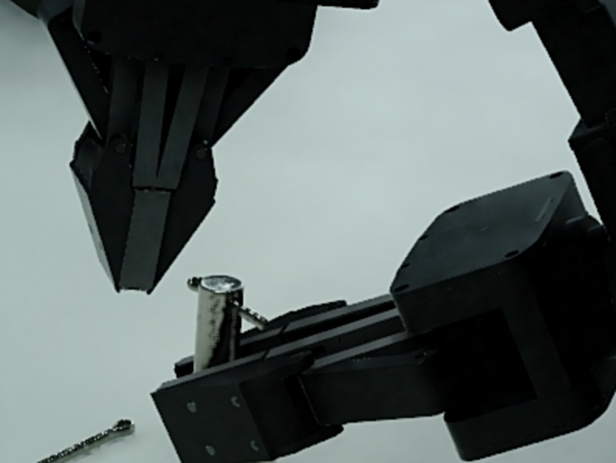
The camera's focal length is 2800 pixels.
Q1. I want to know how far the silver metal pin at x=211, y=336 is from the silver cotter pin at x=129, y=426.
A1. Close to 24.3 cm.

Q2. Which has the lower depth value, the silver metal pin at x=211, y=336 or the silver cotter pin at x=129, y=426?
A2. I'd say the silver metal pin.

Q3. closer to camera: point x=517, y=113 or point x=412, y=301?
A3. It looks like point x=412, y=301 is nearer.

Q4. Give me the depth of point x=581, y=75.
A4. Looks like 77.2 cm.

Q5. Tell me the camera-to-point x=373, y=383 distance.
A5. Point x=373, y=383 sits about 79.8 cm away.

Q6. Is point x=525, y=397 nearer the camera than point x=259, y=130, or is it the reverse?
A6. Pretty sure it's point x=525, y=397.

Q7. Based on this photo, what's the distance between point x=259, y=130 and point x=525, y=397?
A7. Around 60.9 cm, point to point.

